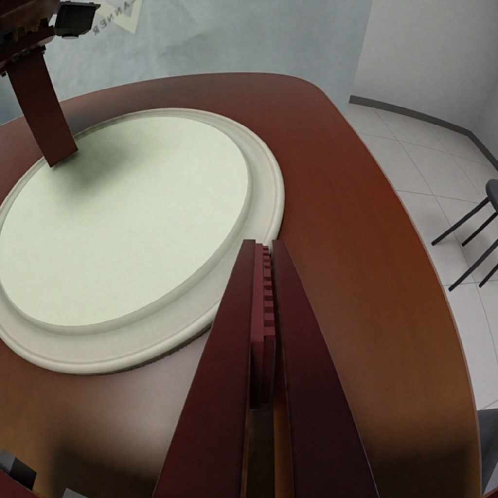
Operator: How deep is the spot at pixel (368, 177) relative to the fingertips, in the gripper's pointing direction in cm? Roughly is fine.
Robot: 7
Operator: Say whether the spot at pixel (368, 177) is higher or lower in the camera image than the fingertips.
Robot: higher
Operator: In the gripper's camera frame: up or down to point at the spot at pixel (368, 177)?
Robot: up
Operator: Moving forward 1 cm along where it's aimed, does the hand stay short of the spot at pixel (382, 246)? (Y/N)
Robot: Y
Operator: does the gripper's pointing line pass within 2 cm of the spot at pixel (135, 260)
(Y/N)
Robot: N
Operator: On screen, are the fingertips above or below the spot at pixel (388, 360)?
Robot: above
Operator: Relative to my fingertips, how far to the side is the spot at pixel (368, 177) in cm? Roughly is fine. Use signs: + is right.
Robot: 6
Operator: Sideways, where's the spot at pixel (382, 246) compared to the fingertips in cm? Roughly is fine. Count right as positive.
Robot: 5
